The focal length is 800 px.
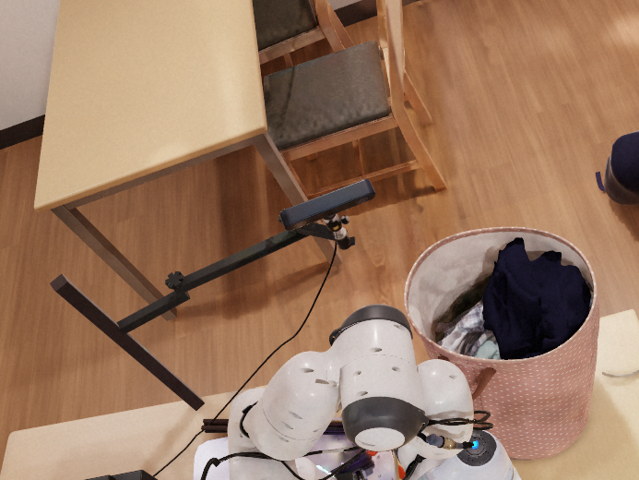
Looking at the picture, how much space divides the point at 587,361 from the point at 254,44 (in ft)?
4.887

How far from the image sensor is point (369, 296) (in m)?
2.812

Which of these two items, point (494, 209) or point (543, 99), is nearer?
point (494, 209)

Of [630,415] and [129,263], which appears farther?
[129,263]

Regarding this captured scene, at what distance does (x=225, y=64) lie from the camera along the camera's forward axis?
2555mm

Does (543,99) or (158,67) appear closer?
(158,67)

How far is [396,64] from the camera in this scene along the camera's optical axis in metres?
2.466

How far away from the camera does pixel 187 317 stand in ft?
10.019

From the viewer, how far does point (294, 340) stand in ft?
9.258

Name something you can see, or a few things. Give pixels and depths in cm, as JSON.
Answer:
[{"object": "backpack", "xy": [629, 172], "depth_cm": 232.5}, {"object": "dining chair", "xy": [323, 92], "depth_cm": 277.6}]

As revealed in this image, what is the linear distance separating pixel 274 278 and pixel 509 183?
36.87 inches

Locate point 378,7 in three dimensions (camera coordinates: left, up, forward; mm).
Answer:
(-201, 790, 2721)

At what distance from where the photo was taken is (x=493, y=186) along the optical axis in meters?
2.888

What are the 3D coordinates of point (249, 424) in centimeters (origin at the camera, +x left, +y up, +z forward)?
(10.8, -28.6, 125.4)

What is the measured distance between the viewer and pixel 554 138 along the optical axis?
2.912 metres

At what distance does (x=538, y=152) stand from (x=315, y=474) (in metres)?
1.837

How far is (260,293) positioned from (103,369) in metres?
0.655

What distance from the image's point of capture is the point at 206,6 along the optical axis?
2776 millimetres
